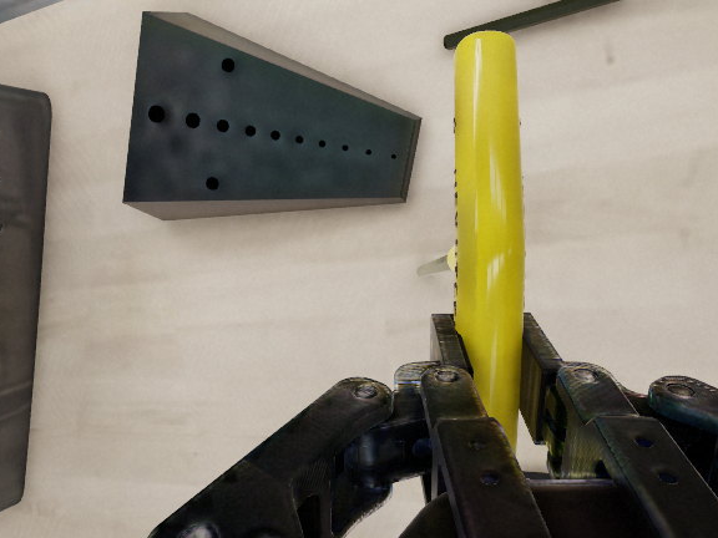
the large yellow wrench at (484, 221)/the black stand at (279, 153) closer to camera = large yellow wrench
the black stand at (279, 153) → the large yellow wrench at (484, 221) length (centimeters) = 24.0
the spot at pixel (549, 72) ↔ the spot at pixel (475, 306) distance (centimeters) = 22.7
